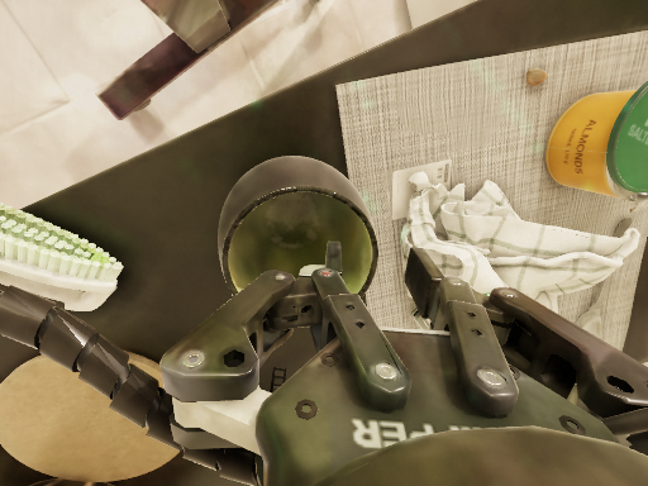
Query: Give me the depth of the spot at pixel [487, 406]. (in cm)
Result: 7.0 centimeters.
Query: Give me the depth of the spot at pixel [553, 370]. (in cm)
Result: 10.8 centimeters.
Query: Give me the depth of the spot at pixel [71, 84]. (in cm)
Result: 81.1 centimeters.
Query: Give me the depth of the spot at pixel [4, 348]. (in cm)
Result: 27.6 centimeters.
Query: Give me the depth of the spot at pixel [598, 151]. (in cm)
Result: 23.7 centimeters.
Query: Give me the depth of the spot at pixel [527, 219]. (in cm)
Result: 31.1 centimeters.
